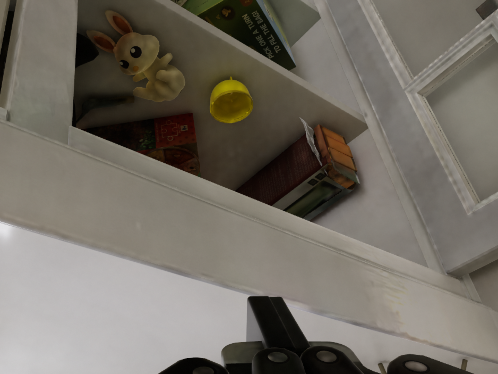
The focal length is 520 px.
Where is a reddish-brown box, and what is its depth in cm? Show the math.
Position in the image: (305, 161)
Opposite edges: (278, 154), (333, 203)
Size in the image = √((333 - 278)² + (203 - 154)²) = 74 px
True size ≈ 11.4 cm
Depth = focal length · true size / size in the image = 520 · 11.4 / 74 = 80.1 cm
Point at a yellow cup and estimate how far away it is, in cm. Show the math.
Position in the image: (224, 103)
Opposite edges: (210, 113), (248, 91)
Size in the image = √((248 - 210)² + (113 - 91)²) = 44 px
True size ≈ 5.7 cm
Depth = focal length · true size / size in the image = 520 · 5.7 / 44 = 67.4 cm
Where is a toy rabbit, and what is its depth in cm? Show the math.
Position in the image: (161, 78)
Opposite edges: (105, 14), (172, 99)
Size in the image = √((172 - 105)² + (99 - 14)²) = 108 px
True size ≈ 12.8 cm
Depth = focal length · true size / size in the image = 520 · 12.8 / 108 = 61.6 cm
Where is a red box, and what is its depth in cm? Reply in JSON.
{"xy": [130, 132], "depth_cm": 73.9}
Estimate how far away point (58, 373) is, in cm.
43.6
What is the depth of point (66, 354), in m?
0.403
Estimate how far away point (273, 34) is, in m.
0.846
